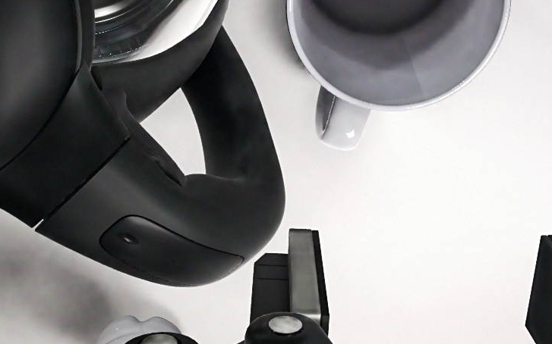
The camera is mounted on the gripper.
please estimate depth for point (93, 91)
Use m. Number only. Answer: 0.202
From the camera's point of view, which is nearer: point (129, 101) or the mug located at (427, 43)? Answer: point (129, 101)
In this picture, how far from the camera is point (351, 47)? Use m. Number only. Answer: 0.376
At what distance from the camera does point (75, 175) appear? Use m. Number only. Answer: 0.204
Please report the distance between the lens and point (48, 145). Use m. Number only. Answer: 0.204
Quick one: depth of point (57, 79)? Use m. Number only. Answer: 0.196
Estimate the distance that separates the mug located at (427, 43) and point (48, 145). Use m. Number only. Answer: 0.217
